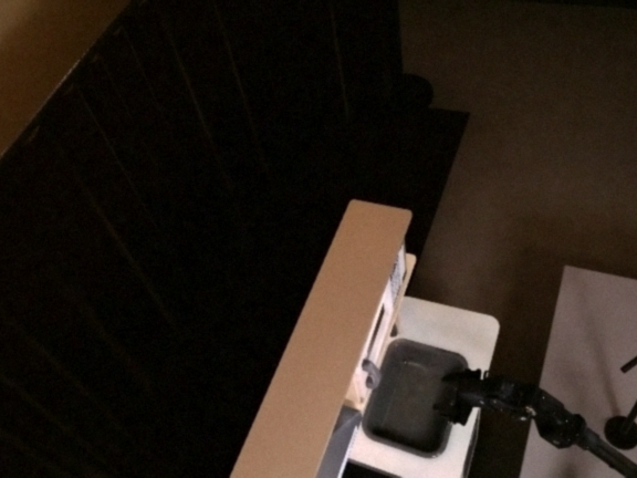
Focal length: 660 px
Depth check: is the spot at x=244, y=422 in front of the spot at x=466, y=331 from the camera's point of view?
=> No
how far between the spot at x=74, y=18 and the spot at x=237, y=245
Report lengths in feet. Number only.
=> 3.1
Pick the farther one: the spot at x=237, y=245 or the spot at x=258, y=437.
=> spot at x=237, y=245
Camera-to-spot at x=108, y=407 range? Report lengths in feet. Number only.
=> 6.5
What depth does the camera see the spot at x=259, y=257 at? Report lengths in feet. Number only.
=> 7.9
Let me know the depth of the spot at x=74, y=18. Report lengths in feet. Number only.
=> 7.1
Estimate, in the real 3D scene, the distance from the spot at x=258, y=437 to the spot at x=259, y=257. Report lengths in feet. Number only.
=> 4.6
